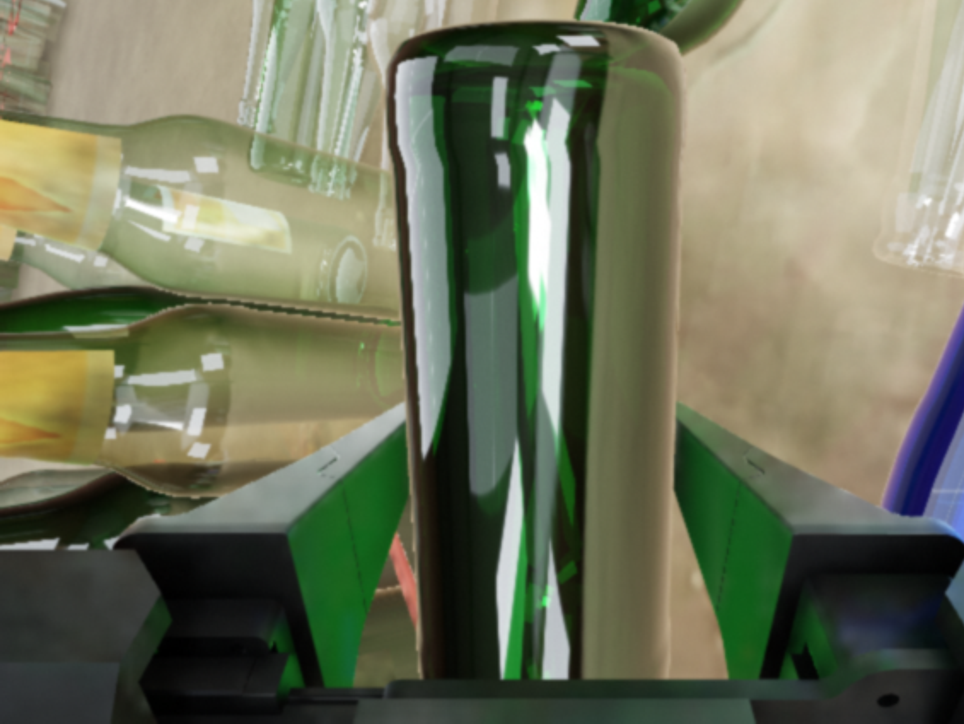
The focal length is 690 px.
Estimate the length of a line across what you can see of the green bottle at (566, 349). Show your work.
True span ≈ 5.8 cm
Endpoints: (401, 349), (677, 349)
Span in pixels = 677 - 401 = 276 px
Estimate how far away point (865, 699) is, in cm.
9.6
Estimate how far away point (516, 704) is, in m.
0.08
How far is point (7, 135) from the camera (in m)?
0.20
